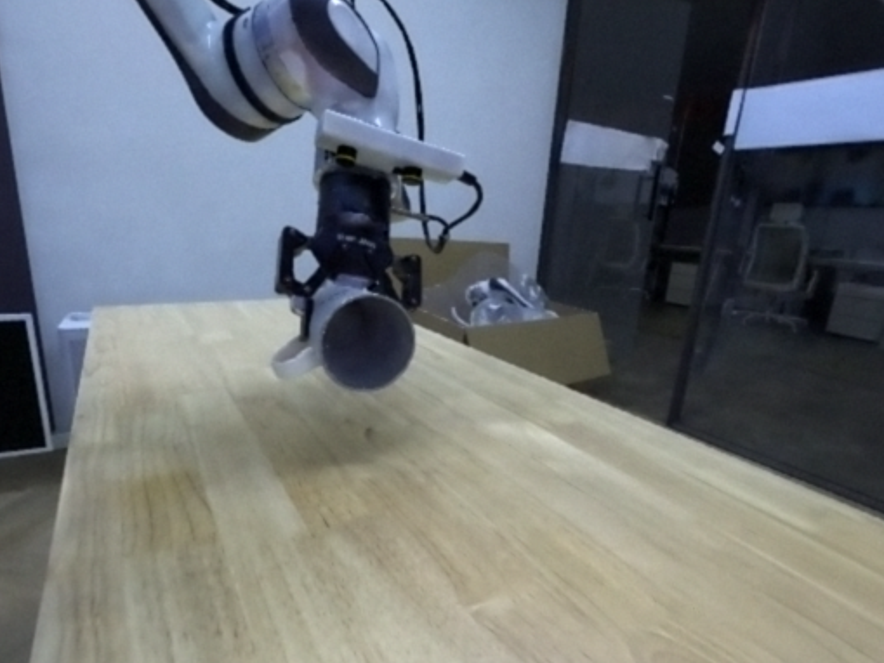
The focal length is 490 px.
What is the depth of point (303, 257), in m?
2.09
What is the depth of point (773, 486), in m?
0.40
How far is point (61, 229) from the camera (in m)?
1.63
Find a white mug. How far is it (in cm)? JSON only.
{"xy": [348, 318], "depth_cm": 51.8}
